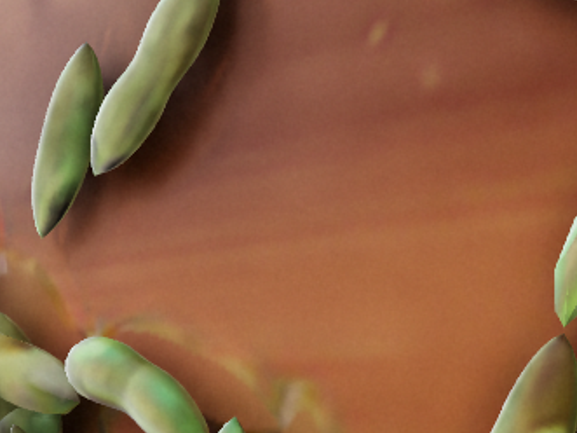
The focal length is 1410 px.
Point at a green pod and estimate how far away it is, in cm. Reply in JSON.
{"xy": [61, 130], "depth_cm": 22.5}
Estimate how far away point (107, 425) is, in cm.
22.4
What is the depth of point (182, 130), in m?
0.215
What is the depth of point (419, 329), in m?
0.176
